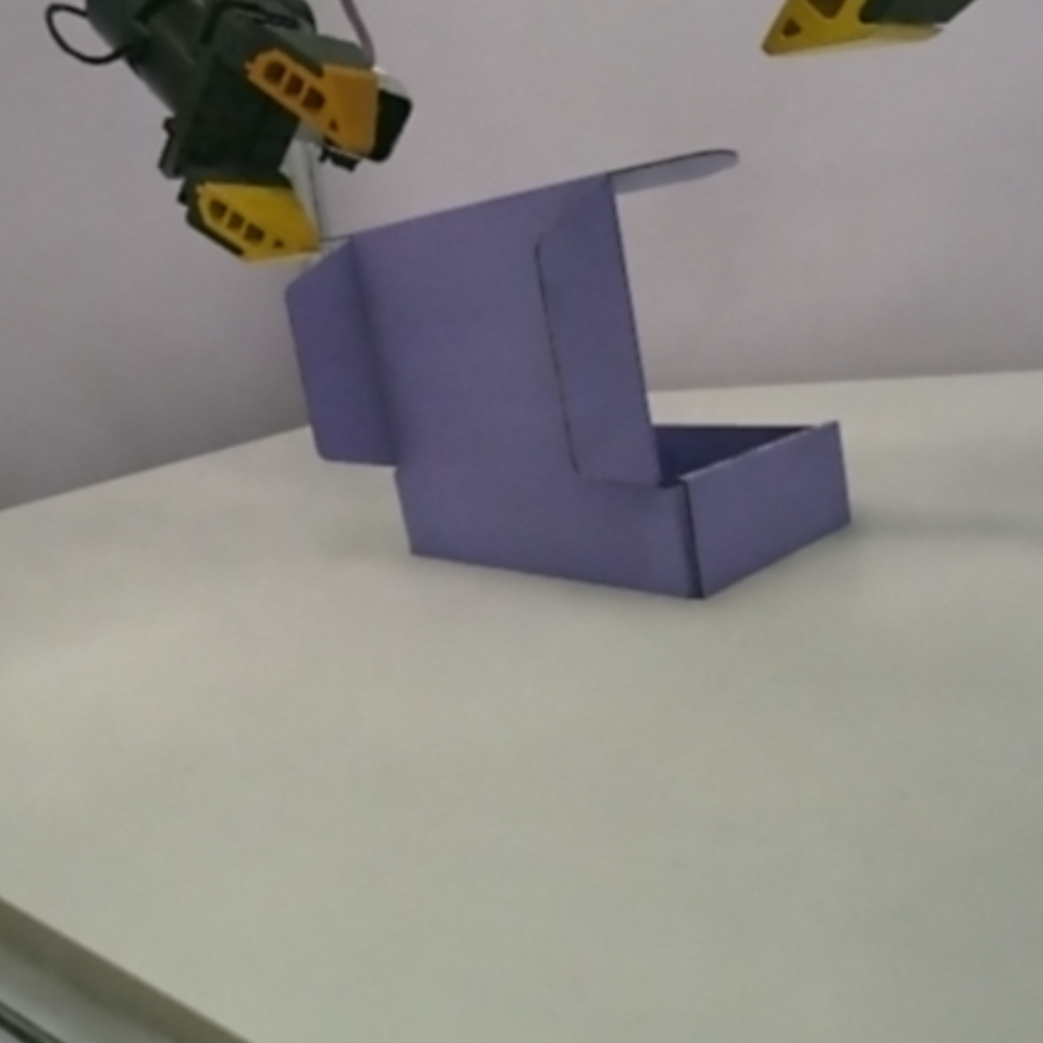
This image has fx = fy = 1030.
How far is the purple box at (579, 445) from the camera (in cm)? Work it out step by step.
Real span ≈ 14.4 cm
Edges: (519, 192), (613, 588)
Span in the image = √((613 − 519)² + (588 − 192)²) = 407 px
Distance = focal length × real span ÷ span in the image = 1030 × 14.4 ÷ 407 = 36.4 cm
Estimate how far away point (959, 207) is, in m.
0.716
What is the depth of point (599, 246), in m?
0.322
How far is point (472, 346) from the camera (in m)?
0.392
